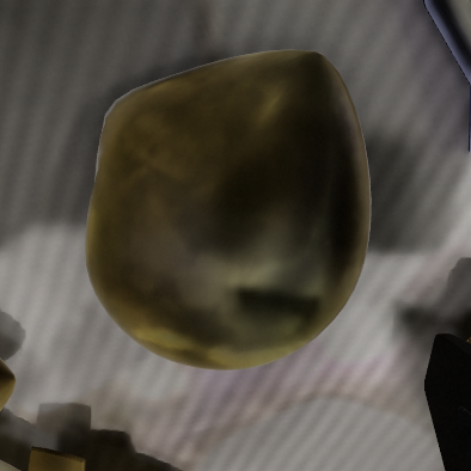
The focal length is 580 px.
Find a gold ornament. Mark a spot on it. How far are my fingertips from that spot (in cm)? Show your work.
Where the fingertips would meet: pixel (207, 358), depth ≈ 11.6 cm
Gold ornament: pixel (262, 158), depth ≈ 12.1 cm
Ahead = object depth - fingertip depth = 12.1 - 11.6 = 0.5 cm
Right of the fingertips ≈ 1.1 cm
Down from the fingertips ≈ -4.1 cm
Straight-line distance = sqrt(ahead^2 + right^2 + down^2) = sqrt(0.5^2 + 1.1^2 + (-4.1)^2) = 4.3 cm
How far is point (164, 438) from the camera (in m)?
0.201
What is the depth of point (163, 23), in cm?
13.4
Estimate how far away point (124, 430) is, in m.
0.199
